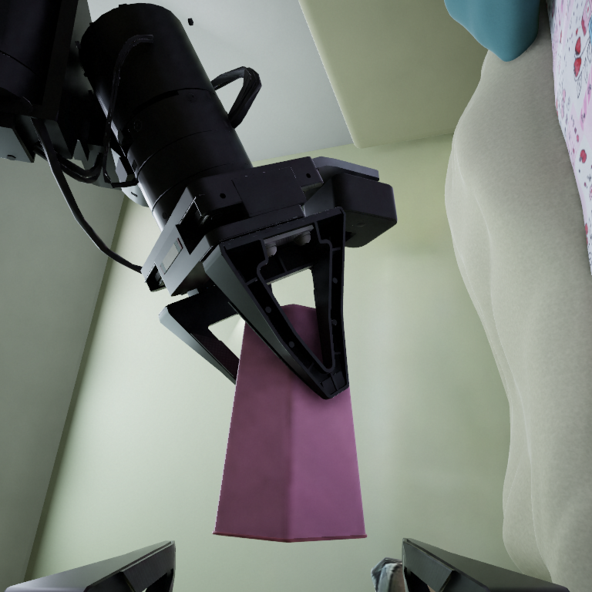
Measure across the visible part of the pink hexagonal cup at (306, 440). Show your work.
Actual size ≈ 5.6 cm
Opposite edges: (229, 428), (356, 448)
Size in pixels = √((356 - 229)² + (448 - 428)²) = 129 px
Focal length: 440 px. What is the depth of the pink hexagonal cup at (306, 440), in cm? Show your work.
Depth = focal length × actual size / size in pixels = 440 × 5.6 / 129 = 19.1 cm
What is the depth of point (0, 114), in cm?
19.4
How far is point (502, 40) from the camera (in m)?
1.107
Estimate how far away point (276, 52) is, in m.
1.775
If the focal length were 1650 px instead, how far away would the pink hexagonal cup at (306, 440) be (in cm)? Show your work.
Depth = focal length × actual size / size in pixels = 1650 × 5.6 / 129 = 71.6 cm
